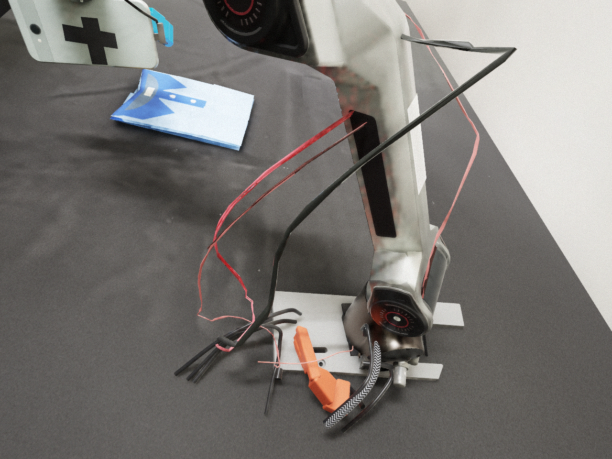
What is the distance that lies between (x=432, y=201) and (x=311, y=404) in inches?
17.00

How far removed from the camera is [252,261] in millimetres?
483

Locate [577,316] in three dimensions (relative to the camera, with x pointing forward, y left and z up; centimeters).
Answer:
(55.9, -44.1, -14.1)

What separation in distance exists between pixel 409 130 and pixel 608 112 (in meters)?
0.607

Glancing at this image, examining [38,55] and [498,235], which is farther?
[498,235]

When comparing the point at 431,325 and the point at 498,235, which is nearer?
the point at 431,325

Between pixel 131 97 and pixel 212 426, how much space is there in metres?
0.537

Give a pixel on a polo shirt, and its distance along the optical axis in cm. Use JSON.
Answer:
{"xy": [203, 115], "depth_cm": 61.4}

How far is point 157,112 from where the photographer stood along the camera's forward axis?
59.1 cm

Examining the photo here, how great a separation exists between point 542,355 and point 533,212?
1.059 feet

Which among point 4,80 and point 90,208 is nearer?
point 90,208

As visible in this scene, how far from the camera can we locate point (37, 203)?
18.17 inches

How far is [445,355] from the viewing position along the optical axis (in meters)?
0.463

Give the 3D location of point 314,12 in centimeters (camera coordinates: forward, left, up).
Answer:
(19.0, -0.5, 12.0)

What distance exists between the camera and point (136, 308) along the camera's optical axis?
0.408m

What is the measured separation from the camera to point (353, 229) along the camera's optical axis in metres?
0.562

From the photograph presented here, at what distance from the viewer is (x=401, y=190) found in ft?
0.870

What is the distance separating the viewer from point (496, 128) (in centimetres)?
83.4
